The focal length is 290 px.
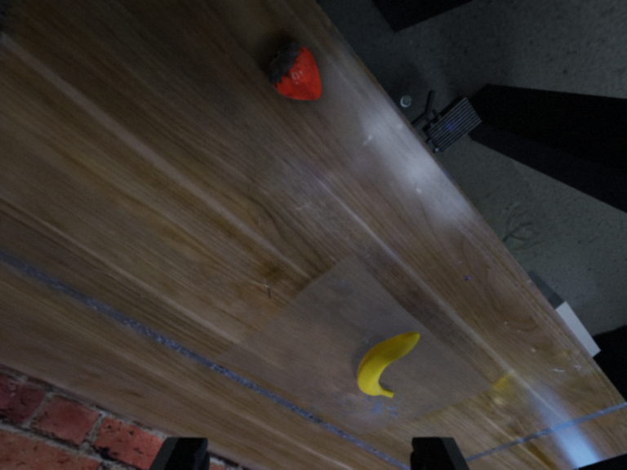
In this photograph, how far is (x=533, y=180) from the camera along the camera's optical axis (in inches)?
48.48

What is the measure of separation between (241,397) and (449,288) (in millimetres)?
428

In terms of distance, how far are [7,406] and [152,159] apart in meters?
0.533

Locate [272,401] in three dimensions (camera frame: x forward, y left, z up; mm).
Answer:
(555, 79, -321)

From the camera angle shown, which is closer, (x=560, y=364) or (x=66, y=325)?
(x=66, y=325)

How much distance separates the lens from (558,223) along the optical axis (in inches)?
52.52

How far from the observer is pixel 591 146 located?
1.863 feet

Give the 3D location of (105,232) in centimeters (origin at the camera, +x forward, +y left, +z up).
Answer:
(36.5, 26.3, 0.4)

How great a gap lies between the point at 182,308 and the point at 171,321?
3.8 cm

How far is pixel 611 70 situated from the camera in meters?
1.024

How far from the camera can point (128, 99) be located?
0.288m

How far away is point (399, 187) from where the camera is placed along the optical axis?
33.3cm

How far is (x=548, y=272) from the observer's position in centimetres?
148.0

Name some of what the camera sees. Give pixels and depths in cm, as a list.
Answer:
- translucent sheet (308, 332): 45.5 cm
- yellow banana (375, 363): 44.6 cm

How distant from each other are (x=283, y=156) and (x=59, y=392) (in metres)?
0.632

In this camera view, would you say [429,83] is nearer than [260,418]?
No

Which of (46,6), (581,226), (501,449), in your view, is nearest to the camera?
(46,6)

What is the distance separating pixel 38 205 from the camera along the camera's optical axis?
34.7cm
